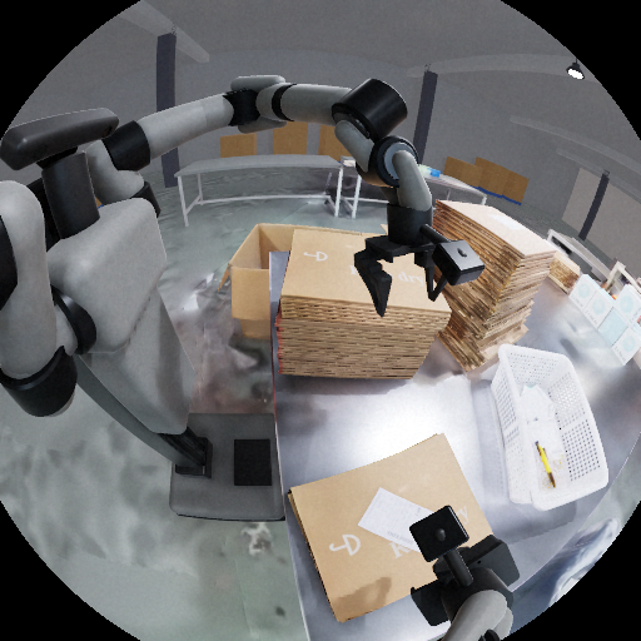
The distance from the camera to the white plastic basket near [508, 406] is 0.44 metres.
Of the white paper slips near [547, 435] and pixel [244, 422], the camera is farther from pixel [244, 422].
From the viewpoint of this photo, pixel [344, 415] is 0.49 metres away.
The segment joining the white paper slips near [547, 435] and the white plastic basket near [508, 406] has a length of 0.21 metres.
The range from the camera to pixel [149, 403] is 0.32 metres.
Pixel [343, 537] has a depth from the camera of 0.29 metres.
